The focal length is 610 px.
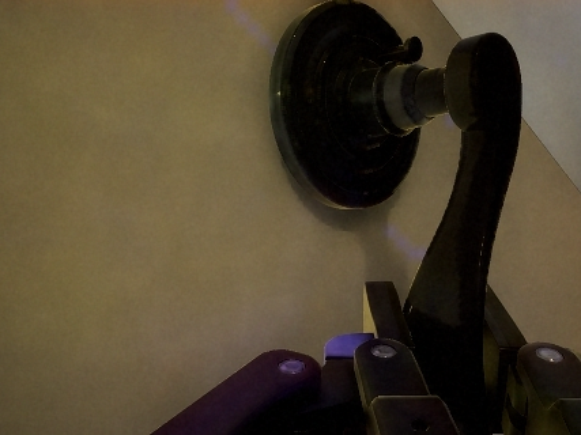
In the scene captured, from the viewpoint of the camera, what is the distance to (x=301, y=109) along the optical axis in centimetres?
17.3

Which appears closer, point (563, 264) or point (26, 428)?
point (26, 428)

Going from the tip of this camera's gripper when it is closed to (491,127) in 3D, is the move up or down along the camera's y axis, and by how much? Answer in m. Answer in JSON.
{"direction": "up", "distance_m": 0.051}

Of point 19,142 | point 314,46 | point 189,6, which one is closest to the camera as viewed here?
point 19,142

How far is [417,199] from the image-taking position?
0.220 m

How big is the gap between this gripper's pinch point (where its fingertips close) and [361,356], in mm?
53

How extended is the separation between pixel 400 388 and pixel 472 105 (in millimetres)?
77

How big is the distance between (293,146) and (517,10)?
34.9 cm

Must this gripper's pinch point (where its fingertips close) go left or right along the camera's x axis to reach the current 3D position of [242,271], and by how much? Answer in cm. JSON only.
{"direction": "left", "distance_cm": 5.0}

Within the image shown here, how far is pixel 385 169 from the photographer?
19.7 cm

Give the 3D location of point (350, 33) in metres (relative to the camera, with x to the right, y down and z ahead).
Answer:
(0.018, -0.057, 0.185)

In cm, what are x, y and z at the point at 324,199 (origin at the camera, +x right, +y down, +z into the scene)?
(1.0, -0.6, 18.2)

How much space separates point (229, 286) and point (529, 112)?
0.358 m

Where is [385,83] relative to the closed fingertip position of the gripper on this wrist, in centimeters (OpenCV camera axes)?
(-1.0, -6.6, 0.5)

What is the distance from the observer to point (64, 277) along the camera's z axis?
0.437 ft

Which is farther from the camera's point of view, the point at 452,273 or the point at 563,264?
the point at 563,264

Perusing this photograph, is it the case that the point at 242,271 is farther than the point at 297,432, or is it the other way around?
the point at 242,271

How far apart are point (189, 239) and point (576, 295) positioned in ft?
0.794

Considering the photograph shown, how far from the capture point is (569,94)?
0.506m

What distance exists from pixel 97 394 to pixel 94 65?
0.244 feet

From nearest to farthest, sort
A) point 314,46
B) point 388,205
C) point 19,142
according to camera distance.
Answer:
1. point 19,142
2. point 314,46
3. point 388,205

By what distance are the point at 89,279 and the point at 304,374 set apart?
2.20 inches

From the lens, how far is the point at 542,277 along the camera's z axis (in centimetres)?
28.9

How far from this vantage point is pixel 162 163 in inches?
5.88

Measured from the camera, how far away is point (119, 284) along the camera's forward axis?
142 mm

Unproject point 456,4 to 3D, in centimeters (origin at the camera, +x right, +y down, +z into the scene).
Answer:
(10.5, -13.5, 38.2)

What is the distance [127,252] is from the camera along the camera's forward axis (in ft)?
0.470
